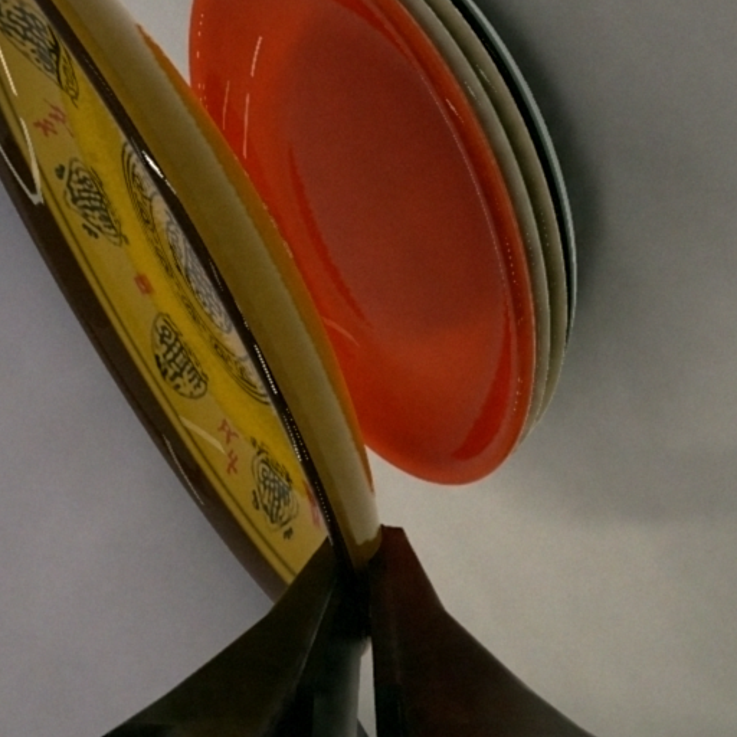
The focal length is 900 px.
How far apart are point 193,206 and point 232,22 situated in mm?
172

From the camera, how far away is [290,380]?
0.345ft

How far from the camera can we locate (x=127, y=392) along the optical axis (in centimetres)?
23.9

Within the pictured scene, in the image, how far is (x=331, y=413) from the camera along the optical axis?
11.3cm

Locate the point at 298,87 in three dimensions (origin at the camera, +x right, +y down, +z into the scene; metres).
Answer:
(-0.019, -0.079, 0.255)

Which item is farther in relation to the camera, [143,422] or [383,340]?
[383,340]

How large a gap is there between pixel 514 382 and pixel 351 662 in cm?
9.0

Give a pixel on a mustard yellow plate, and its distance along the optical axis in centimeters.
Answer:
(153,261), 20.1 centimeters

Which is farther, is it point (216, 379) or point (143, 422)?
point (143, 422)

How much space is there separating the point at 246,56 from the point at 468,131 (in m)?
0.112

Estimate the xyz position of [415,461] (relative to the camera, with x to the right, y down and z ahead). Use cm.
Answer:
(1.4, 2.7, 26.5)

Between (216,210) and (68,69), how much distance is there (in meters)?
0.093

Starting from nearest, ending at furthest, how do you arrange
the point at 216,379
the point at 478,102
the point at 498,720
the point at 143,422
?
the point at 498,720, the point at 478,102, the point at 216,379, the point at 143,422

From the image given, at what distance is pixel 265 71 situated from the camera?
26.4 cm

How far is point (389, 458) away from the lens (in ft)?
0.908

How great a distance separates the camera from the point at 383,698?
83 millimetres

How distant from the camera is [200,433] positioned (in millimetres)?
229

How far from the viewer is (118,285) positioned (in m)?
0.229
